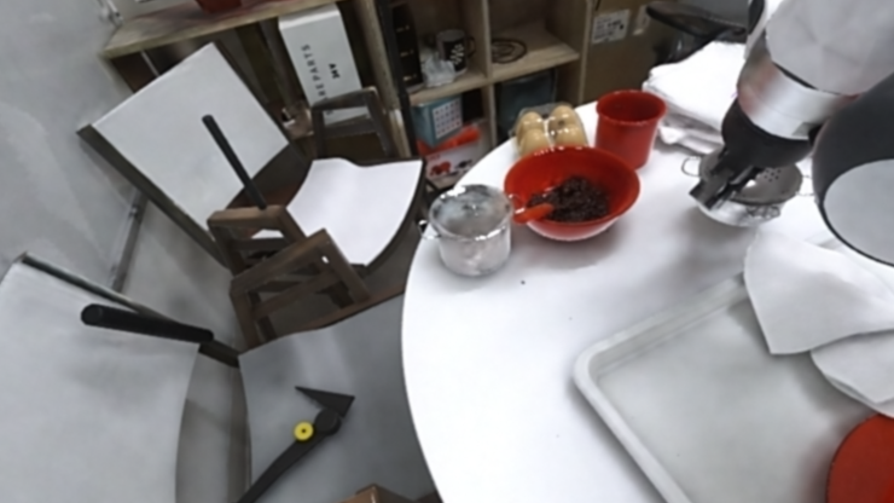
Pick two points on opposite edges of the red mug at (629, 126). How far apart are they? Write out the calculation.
Real span ≈ 8.7 cm
Opposite edges: (598, 115), (655, 136)
Apparent span = √((655 - 598)² + (136 - 115)²) = 61 px
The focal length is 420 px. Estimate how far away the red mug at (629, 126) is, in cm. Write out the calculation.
Depth = focal length × real span / apparent span = 420 × 8.7 / 61 = 59.9 cm
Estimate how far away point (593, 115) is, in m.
0.71
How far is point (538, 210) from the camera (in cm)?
46.3
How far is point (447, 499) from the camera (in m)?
0.35
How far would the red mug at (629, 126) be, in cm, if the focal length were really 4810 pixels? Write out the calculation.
Depth = focal length × real span / apparent span = 4810 × 8.7 / 61 = 686.0 cm
